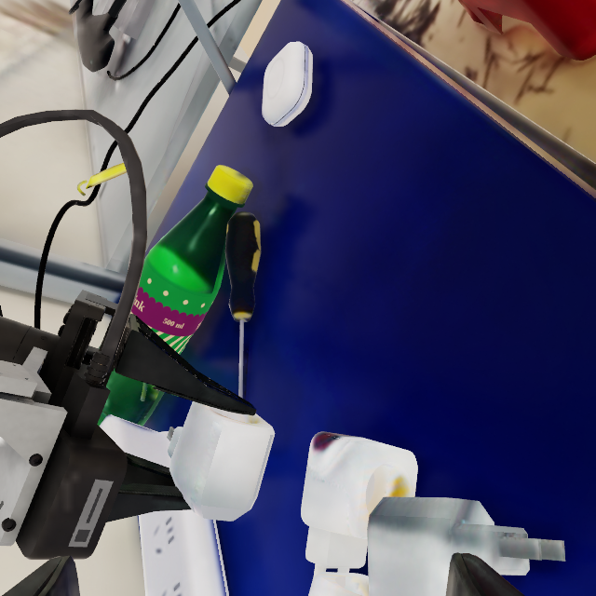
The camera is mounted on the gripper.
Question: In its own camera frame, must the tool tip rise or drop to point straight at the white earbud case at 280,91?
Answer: Up.

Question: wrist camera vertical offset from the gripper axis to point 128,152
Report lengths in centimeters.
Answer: Up by 4.2 cm.

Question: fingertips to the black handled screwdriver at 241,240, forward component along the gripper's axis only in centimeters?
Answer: 36.5 cm.

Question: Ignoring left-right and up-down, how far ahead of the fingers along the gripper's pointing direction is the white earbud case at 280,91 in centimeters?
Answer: 40.8 cm.

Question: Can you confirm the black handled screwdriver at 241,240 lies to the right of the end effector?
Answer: No.

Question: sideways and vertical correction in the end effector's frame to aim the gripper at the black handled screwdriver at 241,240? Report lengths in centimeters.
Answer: Left by 2.2 cm, then down by 4.4 cm.

